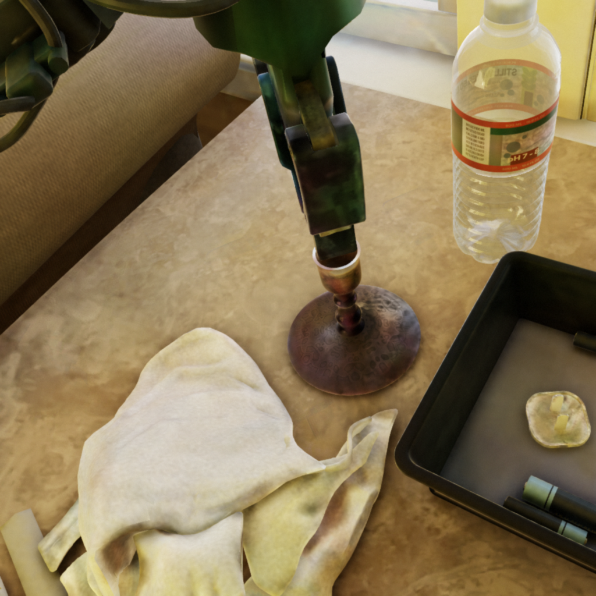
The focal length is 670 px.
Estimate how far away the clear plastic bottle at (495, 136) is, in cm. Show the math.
Actual size: about 6.2 cm
Opposite edges: (451, 136), (553, 138)
Size in the image = sqrt((553 - 451)^2 + (138 - 136)^2) = 102 px
Distance = focal length * actual size / size in the image = 670 * 6.2 / 102 = 40.7 cm
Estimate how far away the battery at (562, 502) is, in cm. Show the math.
Actual size: about 1.4 cm
Opposite edges: (557, 515), (568, 492)
Size in the image = sqrt((568 - 557)^2 + (515 - 492)^2) = 25 px
Distance = focal length * actual size / size in the image = 670 * 1.4 / 25 = 37.5 cm
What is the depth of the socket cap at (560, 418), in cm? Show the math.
Actual size: about 3.5 cm
Opposite edges: (527, 421), (588, 417)
Size in the image = sqrt((588 - 527)^2 + (421 - 417)^2) = 61 px
Distance = focal length * actual size / size in the image = 670 * 3.5 / 61 = 38.4 cm
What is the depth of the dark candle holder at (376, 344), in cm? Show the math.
Actual size: about 8.9 cm
Opposite edges: (305, 305), (420, 339)
Size in the image = sqrt((420 - 305)^2 + (339 - 305)^2) = 120 px
Distance = focal length * actual size / size in the image = 670 * 8.9 / 120 = 49.7 cm
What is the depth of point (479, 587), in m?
0.36
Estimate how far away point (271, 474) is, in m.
0.36
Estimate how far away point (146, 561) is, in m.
0.33
